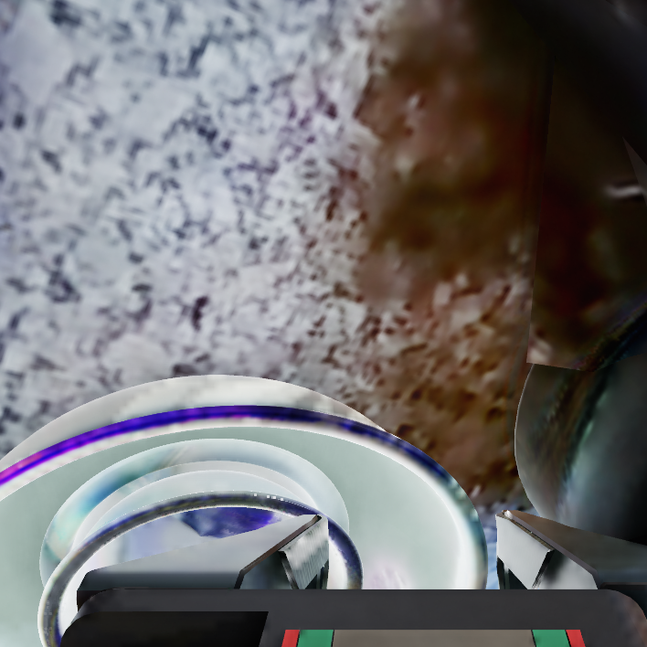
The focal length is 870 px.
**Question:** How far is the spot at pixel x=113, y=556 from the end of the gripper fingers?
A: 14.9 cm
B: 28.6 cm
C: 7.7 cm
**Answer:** B

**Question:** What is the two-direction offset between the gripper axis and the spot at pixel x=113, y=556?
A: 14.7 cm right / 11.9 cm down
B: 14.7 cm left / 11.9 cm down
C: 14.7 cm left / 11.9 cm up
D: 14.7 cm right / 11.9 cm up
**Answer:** B

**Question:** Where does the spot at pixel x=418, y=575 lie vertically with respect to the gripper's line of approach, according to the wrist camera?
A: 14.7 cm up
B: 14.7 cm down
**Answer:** B

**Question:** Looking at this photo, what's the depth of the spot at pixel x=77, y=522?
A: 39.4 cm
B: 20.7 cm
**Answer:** A

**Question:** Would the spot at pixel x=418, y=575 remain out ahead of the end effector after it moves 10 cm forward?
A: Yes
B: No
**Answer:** A

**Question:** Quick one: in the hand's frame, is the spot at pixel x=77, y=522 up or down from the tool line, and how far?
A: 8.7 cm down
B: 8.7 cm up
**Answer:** A

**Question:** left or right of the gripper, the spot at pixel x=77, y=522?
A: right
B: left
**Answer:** B

